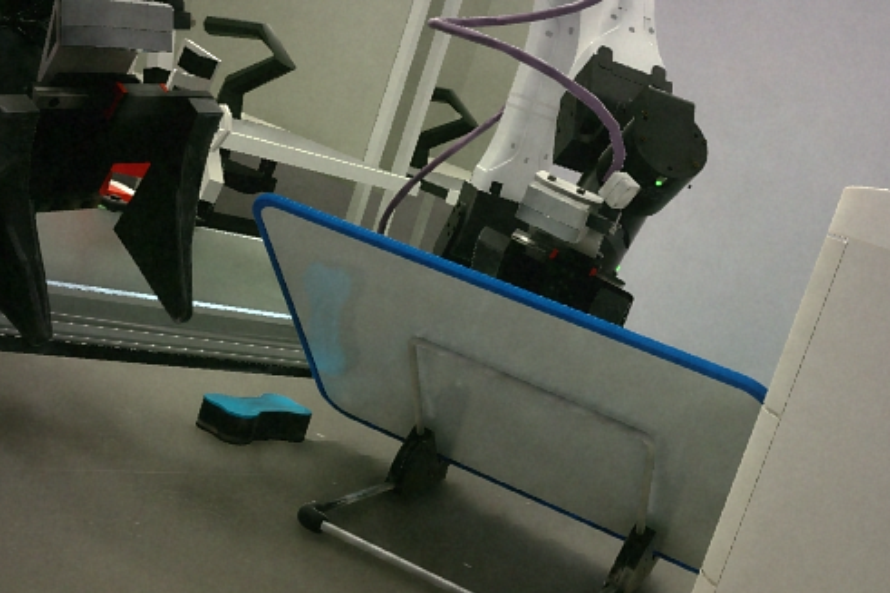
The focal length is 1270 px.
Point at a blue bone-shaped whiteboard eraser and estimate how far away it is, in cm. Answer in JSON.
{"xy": [249, 423], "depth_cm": 75.5}
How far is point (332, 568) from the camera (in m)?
0.619
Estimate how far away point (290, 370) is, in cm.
100.2
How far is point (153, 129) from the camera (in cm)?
69.0
